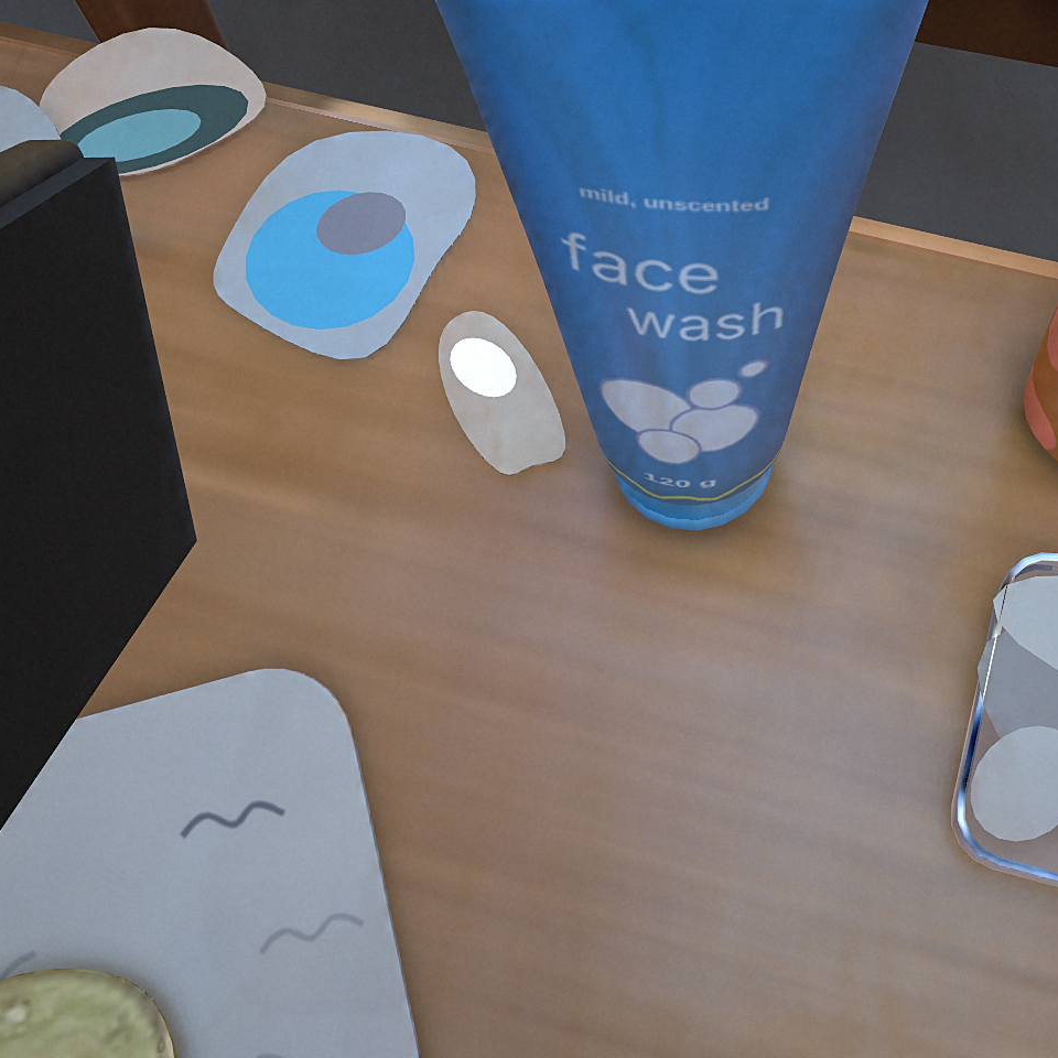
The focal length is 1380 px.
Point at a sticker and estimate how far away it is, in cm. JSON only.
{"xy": [504, 401], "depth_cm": 33.1}
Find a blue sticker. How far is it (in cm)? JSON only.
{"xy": [381, 243], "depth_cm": 34.7}
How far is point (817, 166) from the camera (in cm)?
21.1
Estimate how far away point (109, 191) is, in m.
0.087
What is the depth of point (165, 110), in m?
0.364
